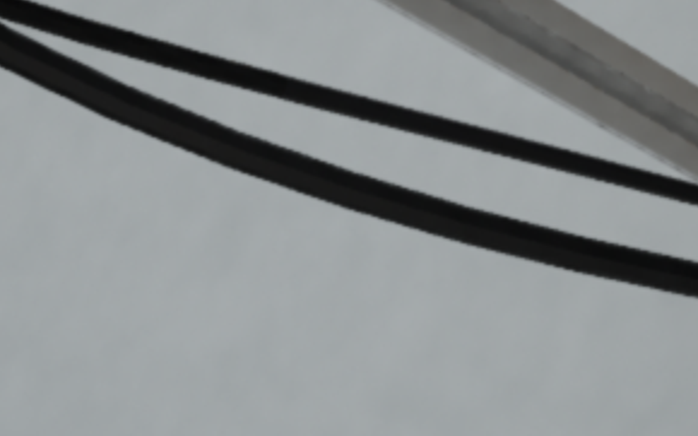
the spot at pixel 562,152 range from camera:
24.5 inches
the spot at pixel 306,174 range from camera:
14.7 inches
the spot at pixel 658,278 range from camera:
15.6 inches
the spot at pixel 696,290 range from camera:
15.7 inches
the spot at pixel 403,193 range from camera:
14.9 inches
